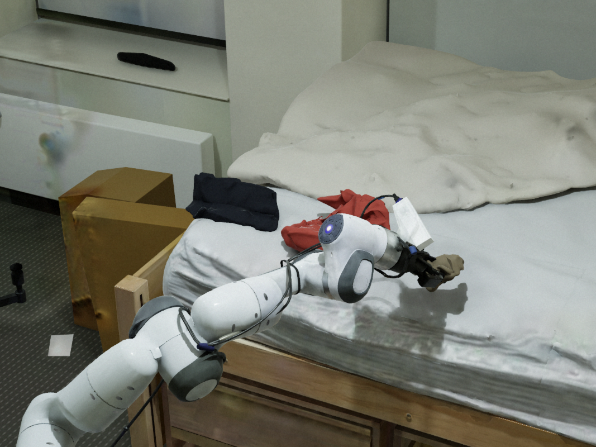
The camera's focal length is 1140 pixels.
For the log: distance between the dark navy folded cloth at (218, 203) and the beige blanket at (545, 142) (m)? Number only.
0.93
Would you say the dark navy folded cloth at (218, 203) sits under 2.1 m away from the camera? Reply YES or NO.
NO
How far does the surface at (293, 241) sit from the surface at (542, 440) (m)? Number only.
0.74
